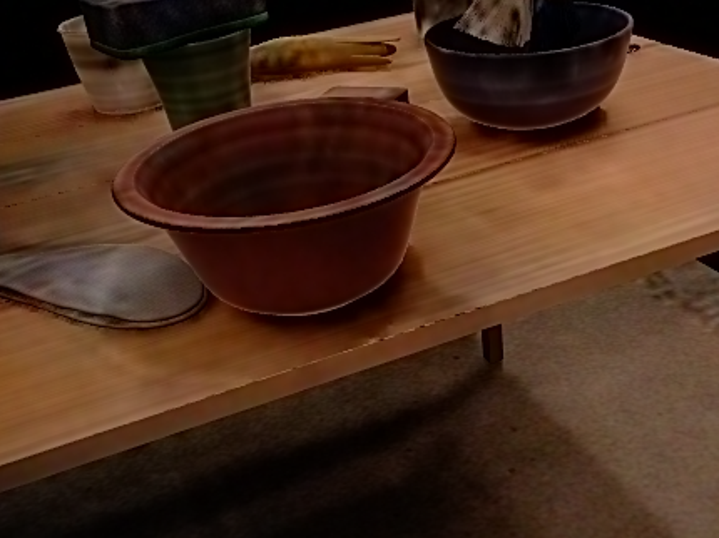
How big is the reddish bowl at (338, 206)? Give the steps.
Actual size ≈ 13.3 cm
Edges: (117, 206), (418, 206)
Size in the image = 418 − 117 = 301 px
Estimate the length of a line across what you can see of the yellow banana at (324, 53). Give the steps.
Actual size ≈ 2.9 cm
Edges: (323, 36), (325, 70)
Size in the image = √((325 − 323)² + (70 − 36)²) = 34 px
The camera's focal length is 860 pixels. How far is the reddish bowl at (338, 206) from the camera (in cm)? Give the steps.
Depth = focal length × actual size / size in the image = 860 × 13.3 / 301 = 38.0 cm
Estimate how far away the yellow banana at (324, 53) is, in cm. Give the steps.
Depth = focal length × actual size / size in the image = 860 × 2.9 / 34 = 73.4 cm
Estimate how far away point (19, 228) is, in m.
0.556
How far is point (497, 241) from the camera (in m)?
0.468
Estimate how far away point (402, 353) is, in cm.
40.6
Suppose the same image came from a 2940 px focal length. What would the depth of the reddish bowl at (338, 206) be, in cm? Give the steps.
Depth = focal length × actual size / size in the image = 2940 × 13.3 / 301 = 129.9 cm
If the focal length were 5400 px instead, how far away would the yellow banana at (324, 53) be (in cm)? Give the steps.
Depth = focal length × actual size / size in the image = 5400 × 2.9 / 34 = 460.6 cm
